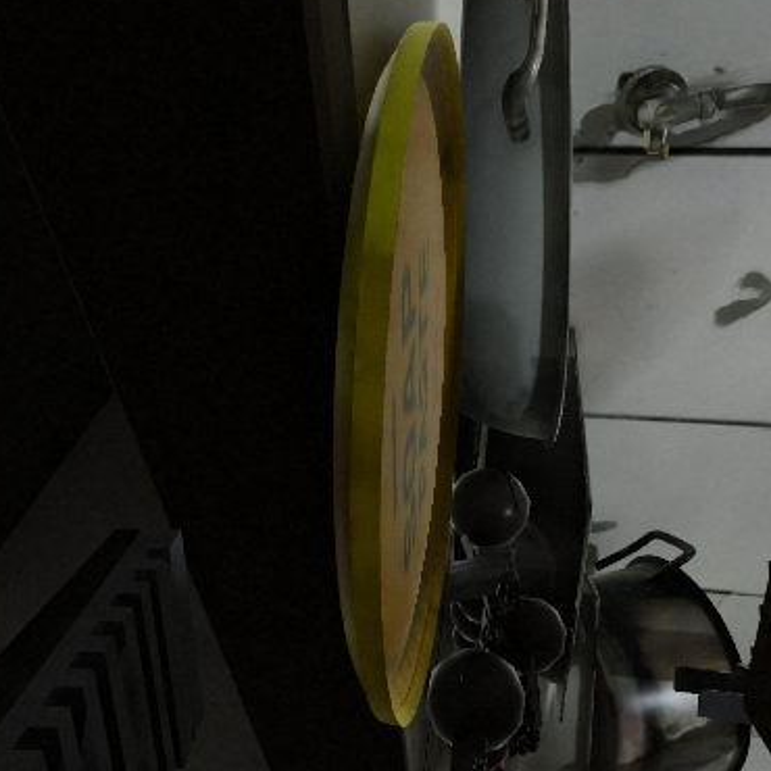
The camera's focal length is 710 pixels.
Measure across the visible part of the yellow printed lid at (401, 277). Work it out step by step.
Actual size ≈ 9.7 cm
Endpoints: (381, 720), (414, 23)
Size in pixels = √((414 − 381)² + (720 − 23)²) = 698 px
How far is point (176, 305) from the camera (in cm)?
10.2
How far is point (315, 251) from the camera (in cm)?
9.3
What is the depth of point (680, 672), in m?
0.707
